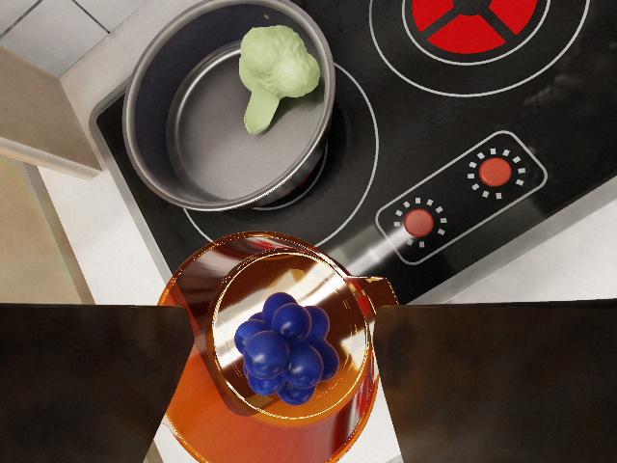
### Find the distance between the green toy vegetable at 267,67 and the camera. Give it in millimeters. Number only.
136

### Please determine whether the point at 225,136 is closer to the camera than the blue toy grapes at 295,336. (Y/N)
N

### Work out which of the point at 116,235 and the point at 385,447 is closer to the camera.
point at 385,447

### Tell me by how much the point at 166,224 is farther from the camera than the point at 207,5. Give it in millimeters. Number only.
25

